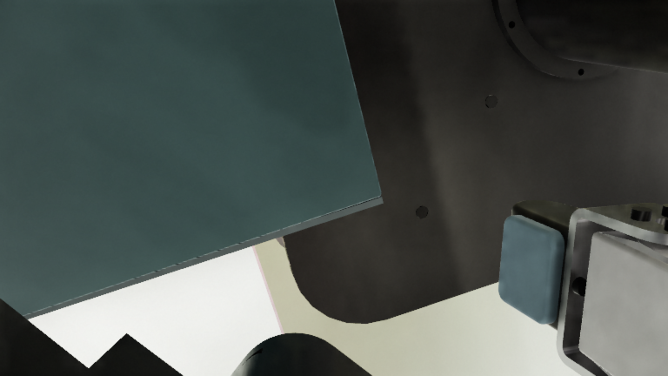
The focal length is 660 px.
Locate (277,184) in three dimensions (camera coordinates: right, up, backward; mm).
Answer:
(-18, 1, -219)

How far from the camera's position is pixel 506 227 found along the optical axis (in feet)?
0.51

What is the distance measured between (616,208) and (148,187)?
13.6 centimetres

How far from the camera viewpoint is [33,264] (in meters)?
0.20

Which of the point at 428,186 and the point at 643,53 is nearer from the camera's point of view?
the point at 643,53

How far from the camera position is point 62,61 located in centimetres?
19.2

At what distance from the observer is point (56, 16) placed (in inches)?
7.44

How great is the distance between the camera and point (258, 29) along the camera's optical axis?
0.20 metres

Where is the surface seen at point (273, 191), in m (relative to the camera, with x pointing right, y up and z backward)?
(-0.020, -0.001, -0.219)

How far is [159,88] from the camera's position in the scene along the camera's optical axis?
0.660ft

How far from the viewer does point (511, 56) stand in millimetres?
625

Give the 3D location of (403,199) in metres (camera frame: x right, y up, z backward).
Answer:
(0.066, -0.011, -0.637)

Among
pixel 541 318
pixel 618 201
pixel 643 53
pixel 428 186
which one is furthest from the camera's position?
pixel 618 201

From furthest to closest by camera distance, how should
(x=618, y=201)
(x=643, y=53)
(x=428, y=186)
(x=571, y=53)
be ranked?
(x=618, y=201) → (x=428, y=186) → (x=571, y=53) → (x=643, y=53)

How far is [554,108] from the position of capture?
652 mm

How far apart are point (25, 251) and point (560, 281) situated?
0.16 m

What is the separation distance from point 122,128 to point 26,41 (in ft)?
0.12

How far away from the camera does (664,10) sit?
1.404ft

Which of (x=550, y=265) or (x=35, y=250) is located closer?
(x=550, y=265)

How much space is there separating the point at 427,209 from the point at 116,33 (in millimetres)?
481

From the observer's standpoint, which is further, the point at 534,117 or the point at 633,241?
the point at 534,117

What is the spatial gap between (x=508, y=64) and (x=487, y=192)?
0.12 meters

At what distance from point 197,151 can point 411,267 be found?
474 mm
